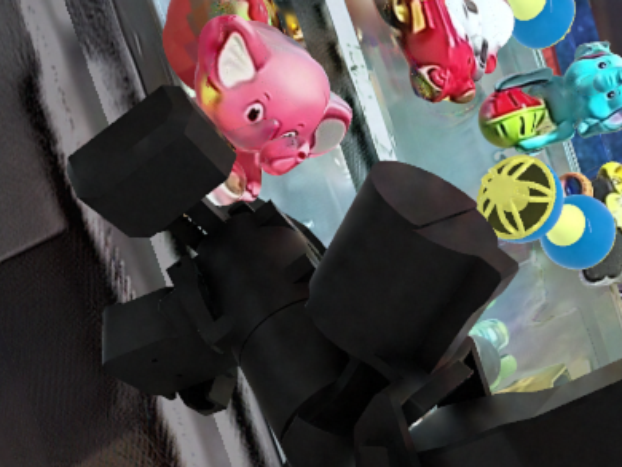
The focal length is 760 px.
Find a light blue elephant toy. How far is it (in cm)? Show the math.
Position in the image: (549, 115)
Edges: (546, 67), (567, 141)
Apparent size = sqrt((567 - 546)**2 + (141 - 67)**2) = 77 px
Real size ~ 5.8 cm
Distance from the camera = focal length * real size / apparent size = 760 * 5.8 / 77 = 57.2 cm
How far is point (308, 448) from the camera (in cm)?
31.0
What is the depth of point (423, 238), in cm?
26.5
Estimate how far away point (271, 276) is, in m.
0.341
